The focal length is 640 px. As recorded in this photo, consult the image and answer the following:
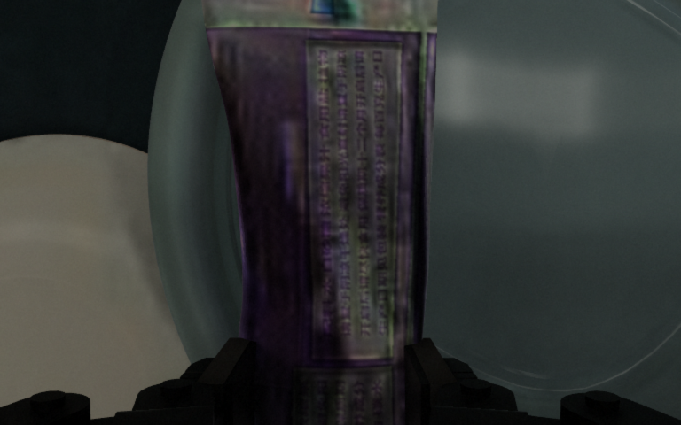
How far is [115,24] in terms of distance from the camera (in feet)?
0.88

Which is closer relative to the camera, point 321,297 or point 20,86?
point 321,297

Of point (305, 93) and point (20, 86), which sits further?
point (20, 86)

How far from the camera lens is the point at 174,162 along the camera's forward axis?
17.5 cm

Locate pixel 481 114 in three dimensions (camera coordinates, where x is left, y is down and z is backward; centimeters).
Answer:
(-5.7, -4.0, -26.0)

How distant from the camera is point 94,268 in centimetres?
25.7

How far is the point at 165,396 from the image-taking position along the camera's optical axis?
101 millimetres

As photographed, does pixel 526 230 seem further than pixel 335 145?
Yes

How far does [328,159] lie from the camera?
13.6 cm

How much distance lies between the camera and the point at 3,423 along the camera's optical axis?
0.09 m

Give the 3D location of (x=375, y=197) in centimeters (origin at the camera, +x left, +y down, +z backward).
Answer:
(-0.8, -0.3, -13.8)

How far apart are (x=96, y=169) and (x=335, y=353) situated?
0.564 feet

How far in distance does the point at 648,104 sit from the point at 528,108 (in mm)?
49

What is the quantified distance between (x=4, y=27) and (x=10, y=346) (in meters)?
0.13

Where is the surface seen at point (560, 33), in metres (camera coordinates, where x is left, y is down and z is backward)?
(-0.089, -0.072, -0.258)

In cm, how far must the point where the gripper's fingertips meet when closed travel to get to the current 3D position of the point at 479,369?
14.2

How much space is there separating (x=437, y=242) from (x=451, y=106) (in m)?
0.06

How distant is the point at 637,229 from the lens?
261 millimetres

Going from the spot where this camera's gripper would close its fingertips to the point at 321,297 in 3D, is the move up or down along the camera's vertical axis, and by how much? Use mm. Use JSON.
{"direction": "up", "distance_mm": 21}

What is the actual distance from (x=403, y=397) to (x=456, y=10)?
17.7cm

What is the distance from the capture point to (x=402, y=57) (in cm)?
14.4

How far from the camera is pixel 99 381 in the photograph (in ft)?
0.85

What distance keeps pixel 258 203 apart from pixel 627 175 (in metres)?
0.18

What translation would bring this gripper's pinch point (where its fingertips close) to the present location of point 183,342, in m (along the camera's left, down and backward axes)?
(0.042, -0.003, -0.037)

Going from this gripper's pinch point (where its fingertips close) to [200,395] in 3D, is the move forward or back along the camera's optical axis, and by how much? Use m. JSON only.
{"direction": "back", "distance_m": 0.040}
